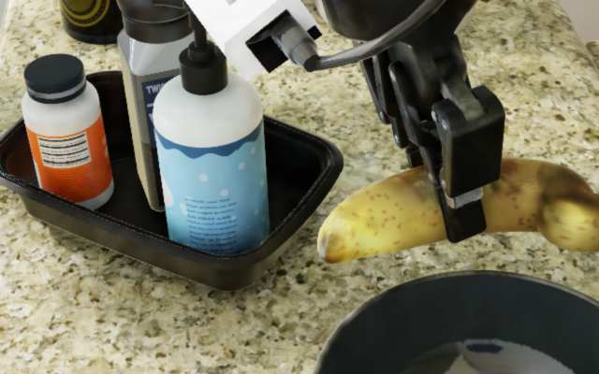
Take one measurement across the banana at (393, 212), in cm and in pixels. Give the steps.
True span ~ 6.2 cm
Opposite edges: (319, 231), (437, 201)
Apparent span = sqrt((437 - 319)**2 + (231 - 201)**2) = 122 px
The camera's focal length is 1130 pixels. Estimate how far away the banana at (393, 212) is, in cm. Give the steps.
Depth = focal length * true span / apparent span = 1130 * 6.2 / 122 = 57.4 cm
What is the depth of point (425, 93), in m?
0.52
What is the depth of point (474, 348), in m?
0.64
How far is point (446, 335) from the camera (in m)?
0.64
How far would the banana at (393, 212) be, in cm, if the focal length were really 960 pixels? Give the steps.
Depth = focal length * true span / apparent span = 960 * 6.2 / 122 = 48.8 cm
